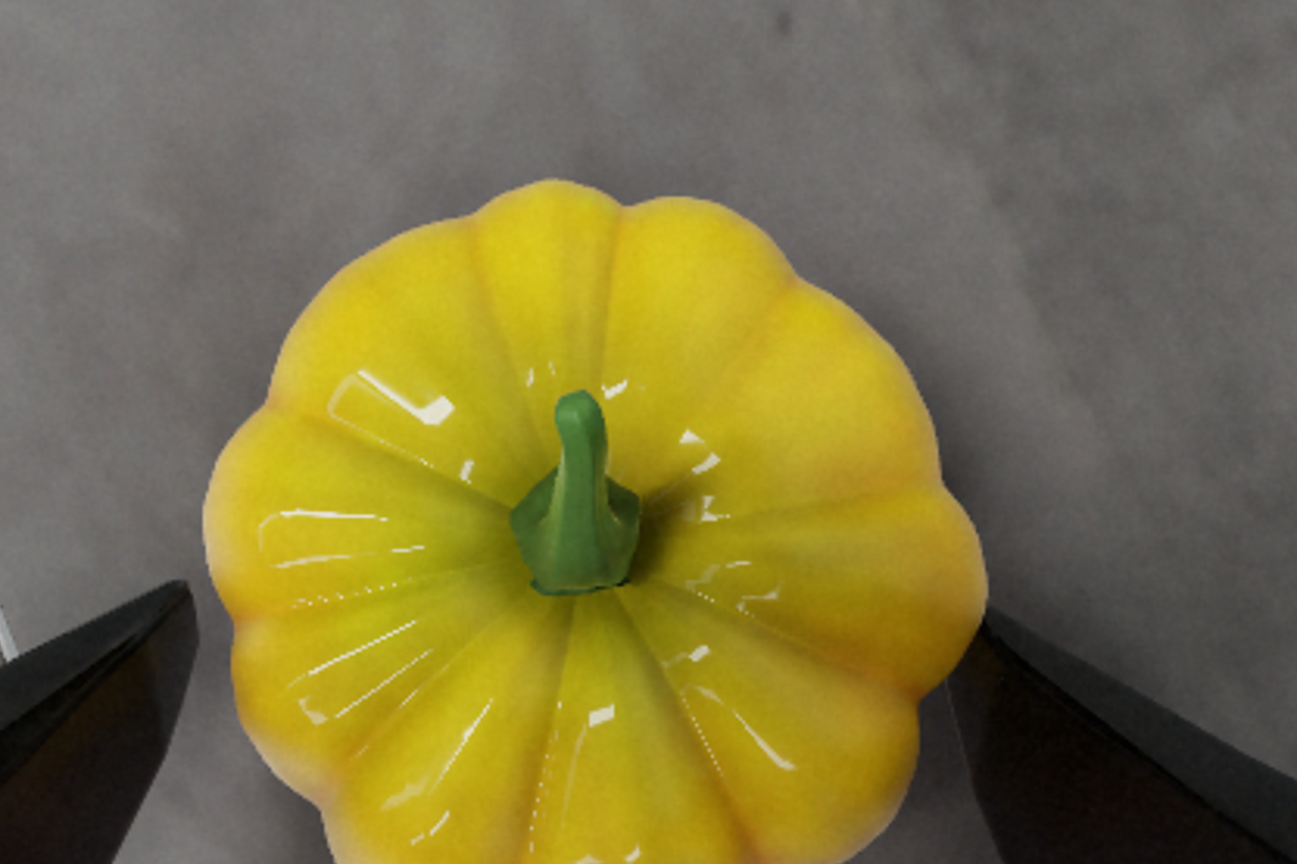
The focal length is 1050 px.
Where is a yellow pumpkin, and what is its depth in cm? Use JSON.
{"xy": [503, 681], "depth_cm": 9.1}
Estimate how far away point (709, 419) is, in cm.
9.6
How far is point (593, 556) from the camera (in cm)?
8.7
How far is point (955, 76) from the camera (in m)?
0.161
